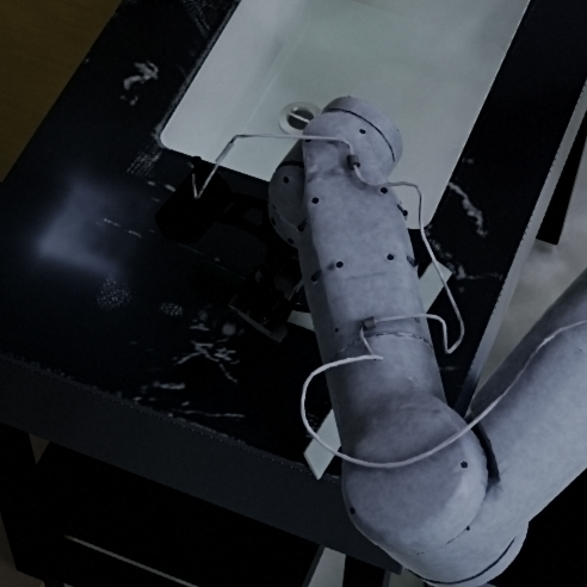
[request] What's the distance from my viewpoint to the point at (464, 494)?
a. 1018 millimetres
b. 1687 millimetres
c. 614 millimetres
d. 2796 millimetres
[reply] a
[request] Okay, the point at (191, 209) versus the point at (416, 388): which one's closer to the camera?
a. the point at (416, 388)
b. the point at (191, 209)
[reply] a
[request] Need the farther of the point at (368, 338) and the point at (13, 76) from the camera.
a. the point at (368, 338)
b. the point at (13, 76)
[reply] b
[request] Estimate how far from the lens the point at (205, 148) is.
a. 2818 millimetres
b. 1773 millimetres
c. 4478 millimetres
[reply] b
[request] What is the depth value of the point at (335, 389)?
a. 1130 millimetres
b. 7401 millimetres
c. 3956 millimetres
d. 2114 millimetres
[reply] a
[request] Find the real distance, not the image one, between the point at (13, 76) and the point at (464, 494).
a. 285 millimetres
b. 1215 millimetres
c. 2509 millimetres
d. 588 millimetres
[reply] b
